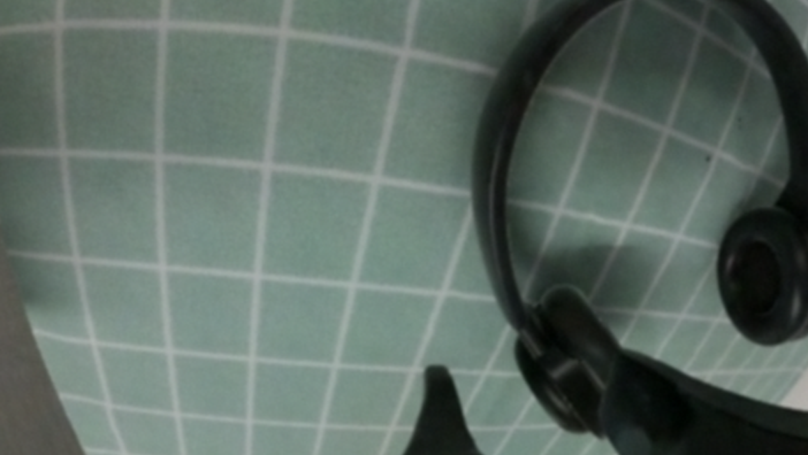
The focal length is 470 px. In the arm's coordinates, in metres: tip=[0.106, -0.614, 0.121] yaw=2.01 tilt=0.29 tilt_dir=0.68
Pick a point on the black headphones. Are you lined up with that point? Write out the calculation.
Black headphones: pixel (785, 275)
Where the gripper would land: (449, 226)
Offset right in the image ~ 0.149 m
Offset up in the image ~ 0.001 m
Image right, in the arm's axes = (cos(yaw), sin(yaw)) = (cos(2.01), sin(2.01)) = (-0.425, 0.905)
Image up, in the arm's axes = (-sin(yaw), cos(yaw)) = (-0.905, -0.425)
Move = offset right * image right + offset up * image up = 0.149 * (-0.425, 0.905) + 0.001 * (-0.905, -0.425) = (-0.064, 0.134) m
Goal = tip + move = (0.106, -0.614) + (-0.064, 0.134) = (0.042, -0.480) m
Length of the move = sqrt((-0.064)**2 + 0.134**2) = 0.148 m
Lined up (within 0.02 m)? 0.148 >= 0.02, so no
